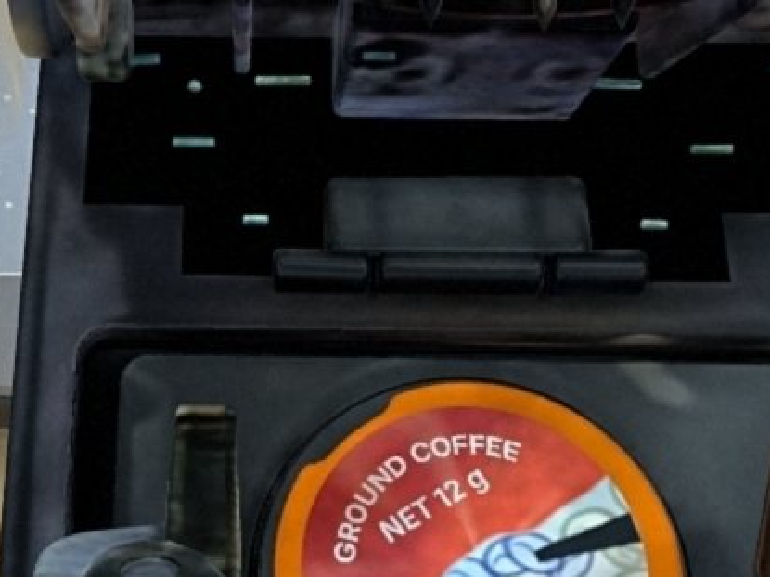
Input: Describe the move, relative to the hand, that would put the fingertips at the spot at 154,167. In centimetres, please.
Output: Left 4.3 cm, up 2.8 cm, forward 4.1 cm
Input: Does the hand have to go higher or lower in its camera image to point at the spot at 754,217?
Output: Up
Input: What's the forward offset of the spot at 754,217 from the fingertips along the tool axis in centimetres?
Output: 3.6 cm
Input: How far are you from the spot at 25,353? Measure from the fingertips. In centimetres, please.
Output: 6.4 cm
